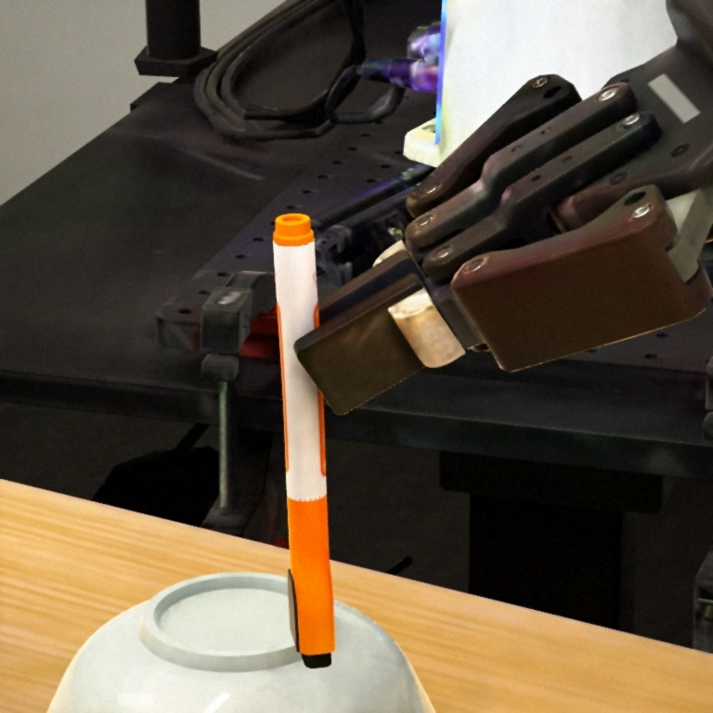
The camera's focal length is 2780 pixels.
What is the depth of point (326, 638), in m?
0.728
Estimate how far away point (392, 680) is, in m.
0.799
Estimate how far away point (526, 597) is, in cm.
123.4
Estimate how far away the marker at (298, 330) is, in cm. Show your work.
True size ≈ 7.7 cm
Edges: (292, 213), (308, 501)
Apparent size = √((308 − 292)² + (501 − 213)²) = 288 px
Depth = focal length × true size / apparent size = 2780 × 7.7 / 288 = 74.3 cm
